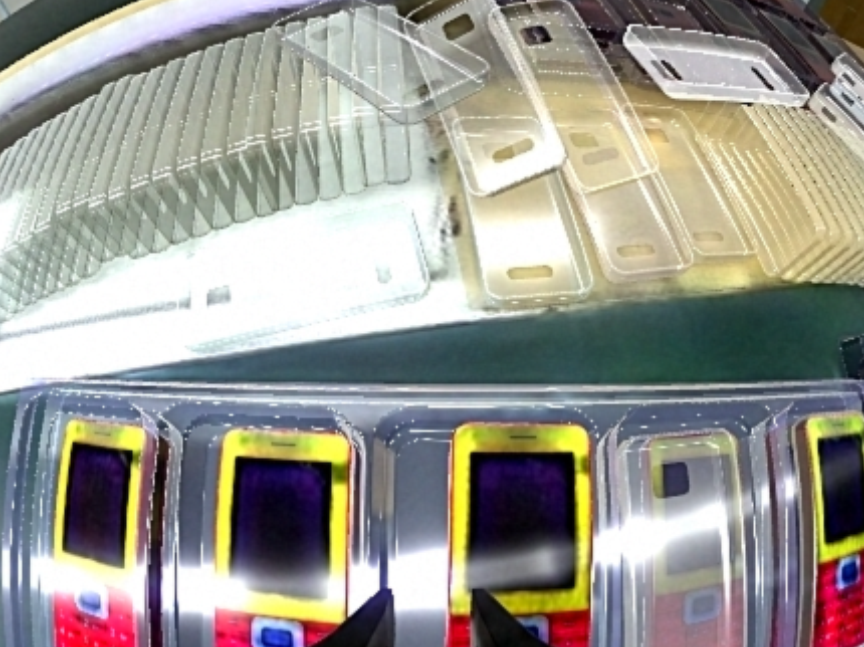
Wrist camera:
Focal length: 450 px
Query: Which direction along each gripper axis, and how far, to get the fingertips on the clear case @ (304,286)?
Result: Left by 6.3 centimeters, up by 7.7 centimeters, forward by 13.0 centimeters
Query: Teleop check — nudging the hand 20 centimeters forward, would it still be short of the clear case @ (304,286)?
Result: No
